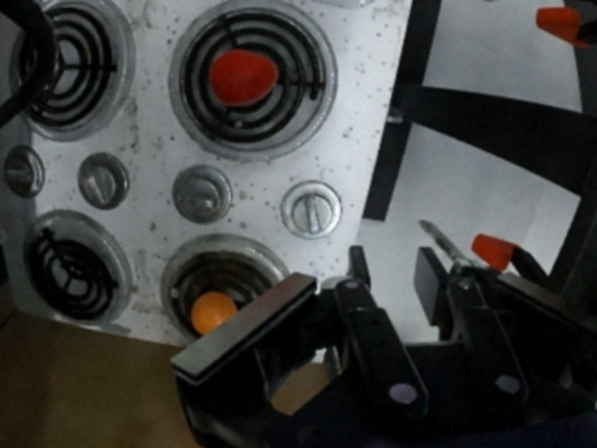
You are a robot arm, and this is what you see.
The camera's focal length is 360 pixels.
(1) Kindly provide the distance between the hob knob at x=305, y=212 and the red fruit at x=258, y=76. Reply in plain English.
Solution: From the hob knob at x=305, y=212 to the red fruit at x=258, y=76 it is 4.8 inches.
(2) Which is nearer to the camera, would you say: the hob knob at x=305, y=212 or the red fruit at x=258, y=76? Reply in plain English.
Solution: Between the red fruit at x=258, y=76 and the hob knob at x=305, y=212, the nearer to the camera turns out to be the red fruit.
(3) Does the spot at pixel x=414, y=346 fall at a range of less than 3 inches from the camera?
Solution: No
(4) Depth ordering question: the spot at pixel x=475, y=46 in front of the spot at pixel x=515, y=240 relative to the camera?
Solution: Yes
